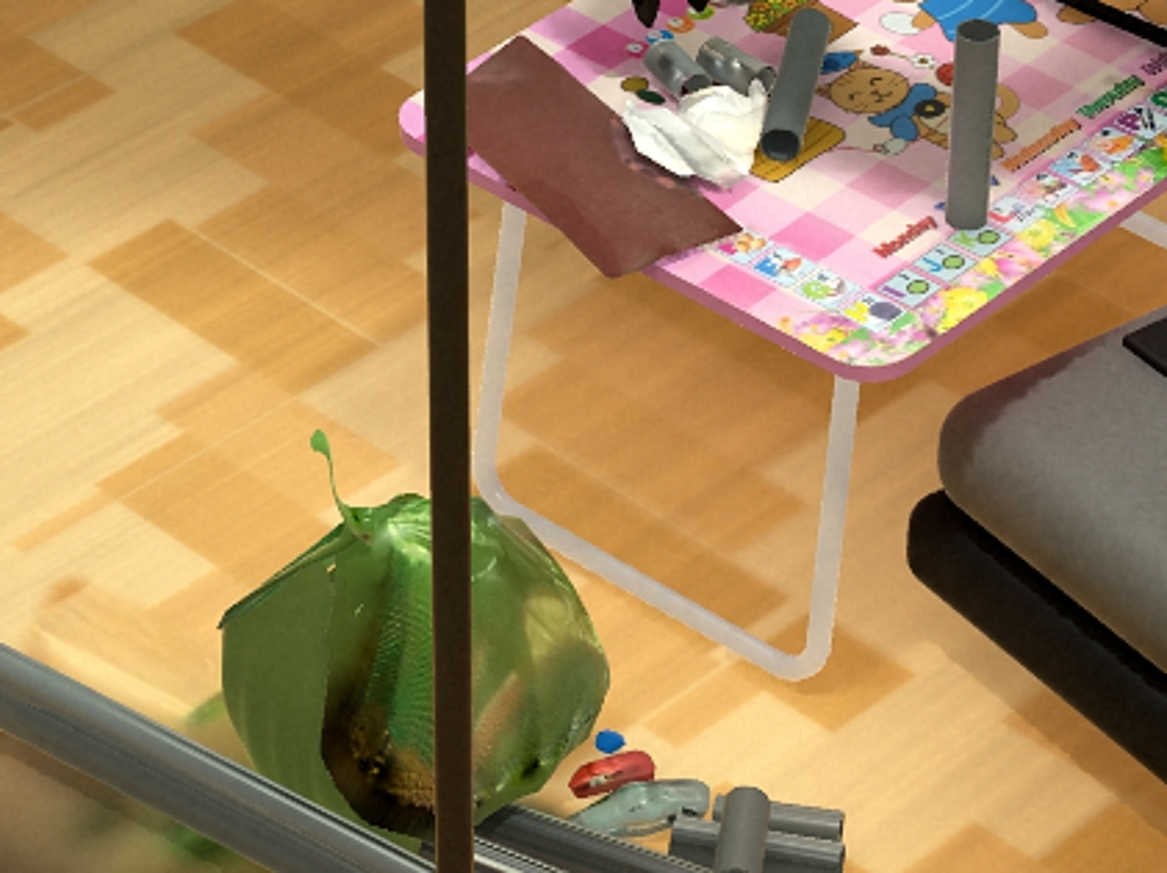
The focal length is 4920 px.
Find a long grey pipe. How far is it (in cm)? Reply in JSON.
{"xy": [73, 727], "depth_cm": 304.1}
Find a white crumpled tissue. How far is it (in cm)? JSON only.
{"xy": [672, 139], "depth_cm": 310.4}
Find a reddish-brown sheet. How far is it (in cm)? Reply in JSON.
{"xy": [647, 214], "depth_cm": 305.1}
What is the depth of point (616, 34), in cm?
322.0
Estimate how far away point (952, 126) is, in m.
3.021
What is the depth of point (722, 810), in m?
3.030
